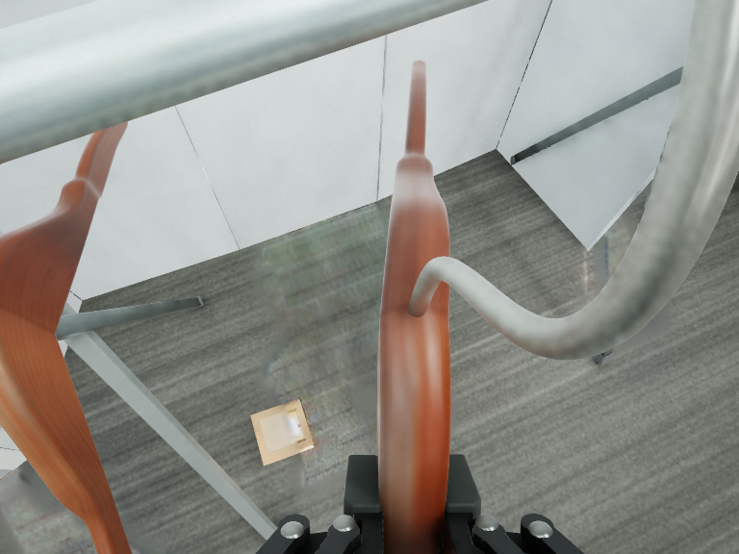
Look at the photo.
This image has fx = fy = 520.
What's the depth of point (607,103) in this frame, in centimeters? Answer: 115 cm
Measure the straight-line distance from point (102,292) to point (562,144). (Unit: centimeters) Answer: 127 cm
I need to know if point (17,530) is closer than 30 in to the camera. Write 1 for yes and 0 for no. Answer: 0
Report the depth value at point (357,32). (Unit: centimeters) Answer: 13 cm
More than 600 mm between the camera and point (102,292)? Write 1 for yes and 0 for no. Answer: 1
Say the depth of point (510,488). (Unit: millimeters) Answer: 1226 mm
